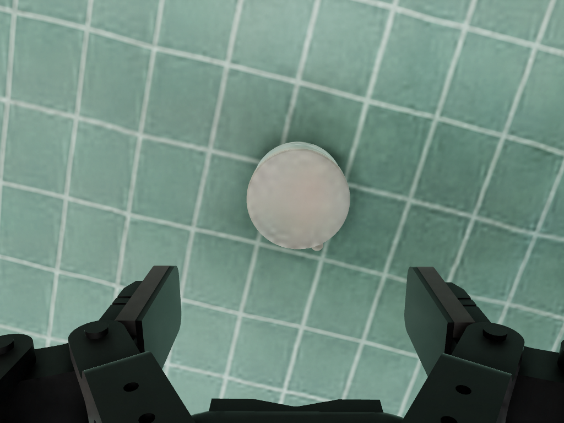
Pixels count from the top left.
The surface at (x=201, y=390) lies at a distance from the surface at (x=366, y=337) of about 113 mm.
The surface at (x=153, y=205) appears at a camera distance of 276 mm.
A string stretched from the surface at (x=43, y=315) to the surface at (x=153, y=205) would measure 104 mm.
